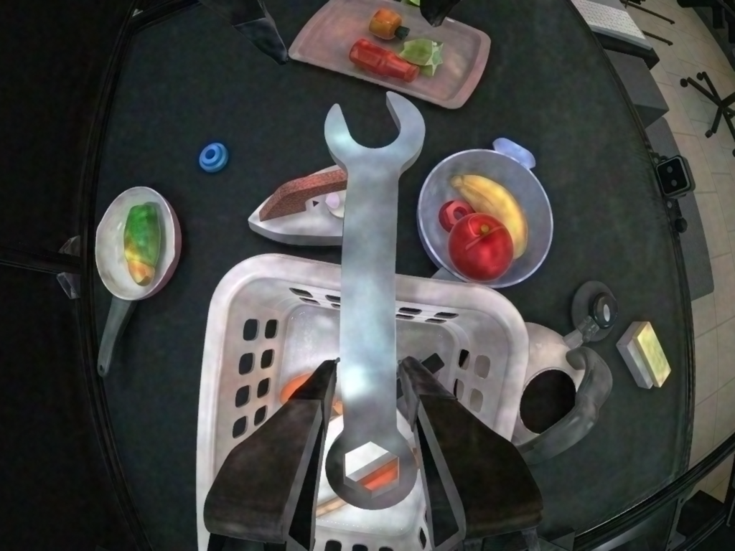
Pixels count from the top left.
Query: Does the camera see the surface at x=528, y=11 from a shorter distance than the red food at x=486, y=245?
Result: no
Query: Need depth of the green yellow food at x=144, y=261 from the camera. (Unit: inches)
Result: about 11.0 in
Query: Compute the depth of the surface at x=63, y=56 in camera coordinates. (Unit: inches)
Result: about 9.5 in
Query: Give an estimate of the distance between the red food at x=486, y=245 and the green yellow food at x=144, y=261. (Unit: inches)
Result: about 12.3 in
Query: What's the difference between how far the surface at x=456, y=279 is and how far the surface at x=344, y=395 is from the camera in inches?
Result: about 4.9 in
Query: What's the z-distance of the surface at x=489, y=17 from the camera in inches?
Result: about 13.5 in
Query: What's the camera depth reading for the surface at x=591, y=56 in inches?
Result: about 13.2 in
